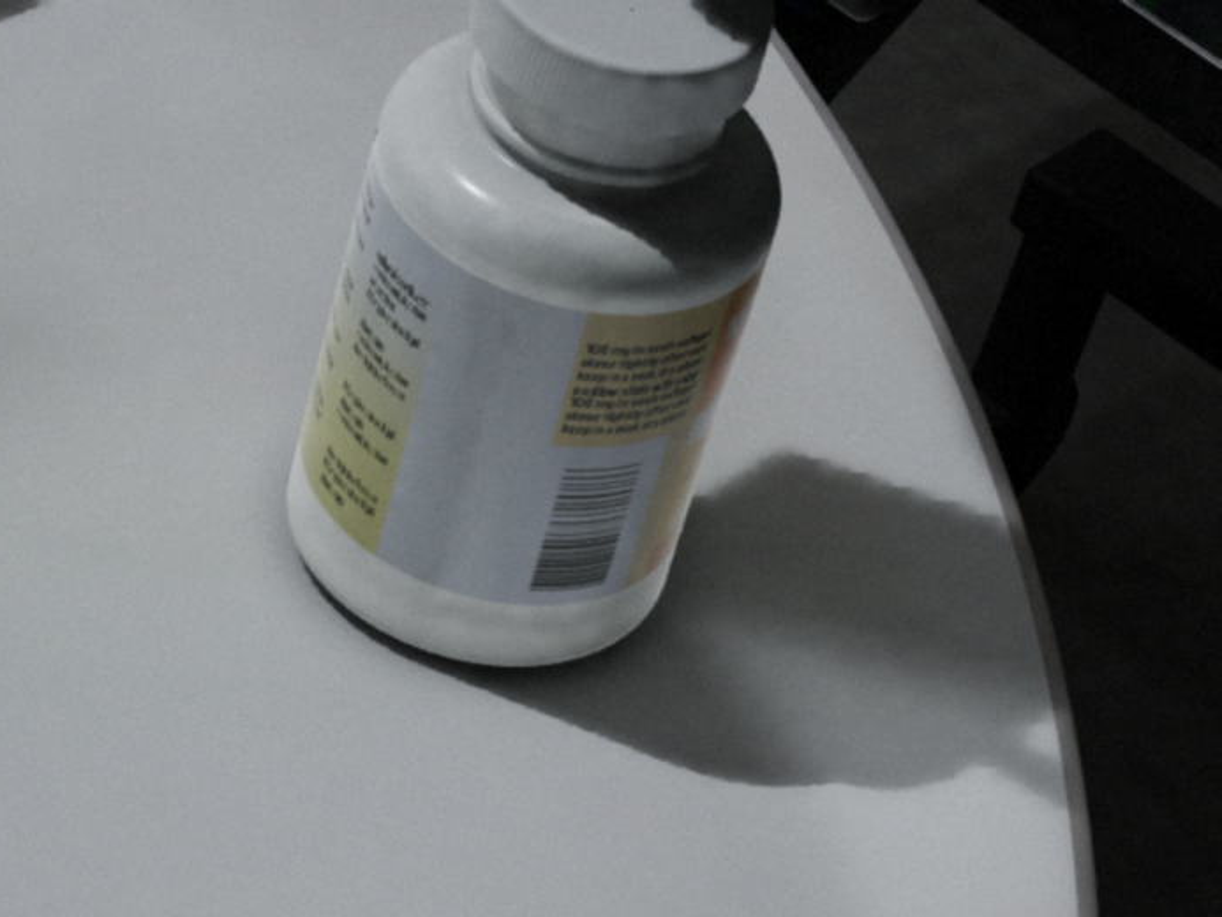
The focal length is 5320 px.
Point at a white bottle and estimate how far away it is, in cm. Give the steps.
Location: (466, 402)
Edges: (331, 308), (717, 415)
Apparent size = sqrt((717 - 331)**2 + (415 - 308)**2) = 401 px
Physical size ~ 5.6 cm
Depth = focal length * physical size / apparent size = 5320 * 5.6 / 401 = 74.3 cm
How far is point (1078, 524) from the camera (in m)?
2.64
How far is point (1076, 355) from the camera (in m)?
2.54
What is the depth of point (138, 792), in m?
0.73
